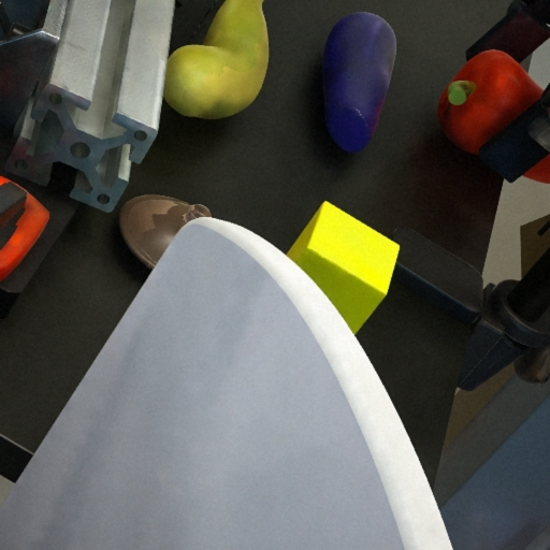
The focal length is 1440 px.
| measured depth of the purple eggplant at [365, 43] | 65.1cm |
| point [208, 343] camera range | 31.8cm |
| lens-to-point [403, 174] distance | 64.2cm |
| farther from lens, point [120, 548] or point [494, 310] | Point [494, 310] |
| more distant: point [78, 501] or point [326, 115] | Point [326, 115] |
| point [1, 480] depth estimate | 134.3cm |
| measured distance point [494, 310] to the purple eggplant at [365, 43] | 14.4cm |
